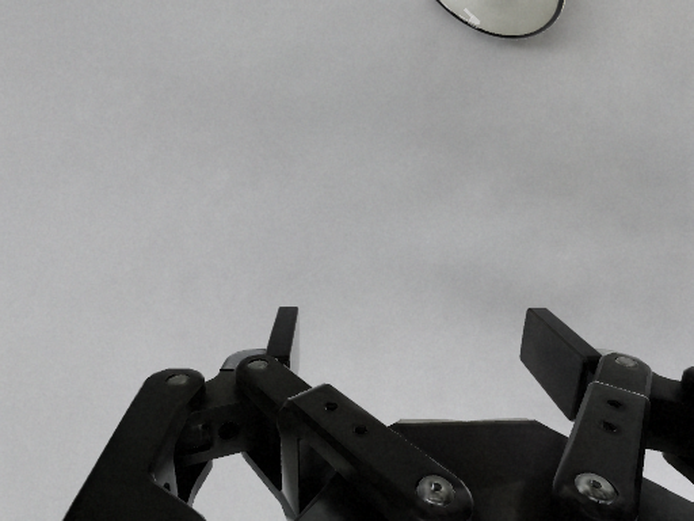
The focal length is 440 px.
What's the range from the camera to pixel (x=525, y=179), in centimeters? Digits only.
28.5
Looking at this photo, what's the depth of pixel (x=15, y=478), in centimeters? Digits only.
33.6
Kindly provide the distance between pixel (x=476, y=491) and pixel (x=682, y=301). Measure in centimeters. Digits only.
27.7
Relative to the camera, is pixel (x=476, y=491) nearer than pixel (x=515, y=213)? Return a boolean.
true
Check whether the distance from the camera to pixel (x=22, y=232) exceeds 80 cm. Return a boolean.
false
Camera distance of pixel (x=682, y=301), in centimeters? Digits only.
27.8
